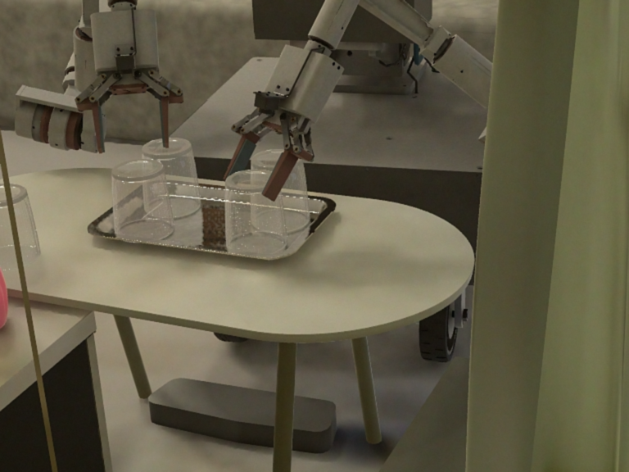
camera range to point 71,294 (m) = 1.48
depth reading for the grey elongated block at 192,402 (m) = 1.91
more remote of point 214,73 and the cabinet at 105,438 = point 214,73
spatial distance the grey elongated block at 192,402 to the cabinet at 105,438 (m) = 0.38
